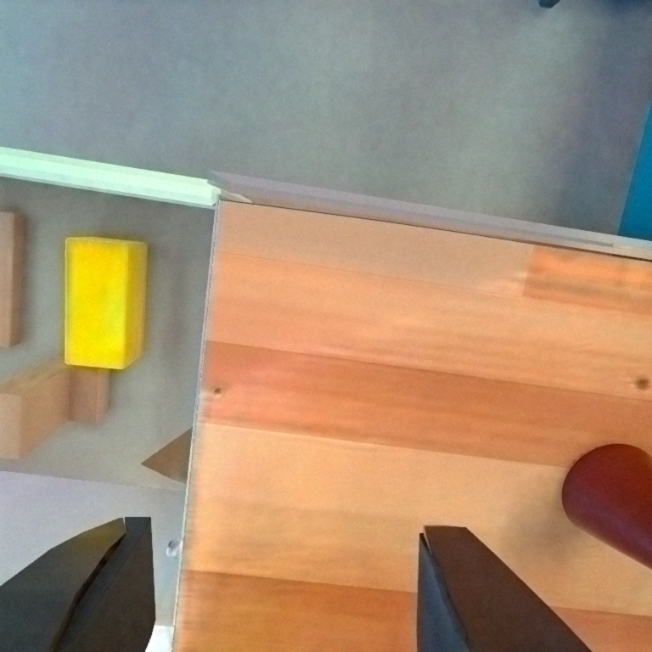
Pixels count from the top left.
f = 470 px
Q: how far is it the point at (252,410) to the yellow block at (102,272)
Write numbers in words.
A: One hundred seven millimetres
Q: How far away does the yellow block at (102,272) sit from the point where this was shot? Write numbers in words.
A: Two hundred seventeen millimetres
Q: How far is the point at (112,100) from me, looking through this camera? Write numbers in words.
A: Six hundred thirty-seven millimetres
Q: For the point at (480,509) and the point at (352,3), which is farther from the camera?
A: The point at (352,3)
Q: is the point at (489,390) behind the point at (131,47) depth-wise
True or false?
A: False
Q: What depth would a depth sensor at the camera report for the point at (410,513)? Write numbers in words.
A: One hundred seventy-seven millimetres
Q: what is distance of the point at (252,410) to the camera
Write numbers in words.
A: One hundred sixty-seven millimetres
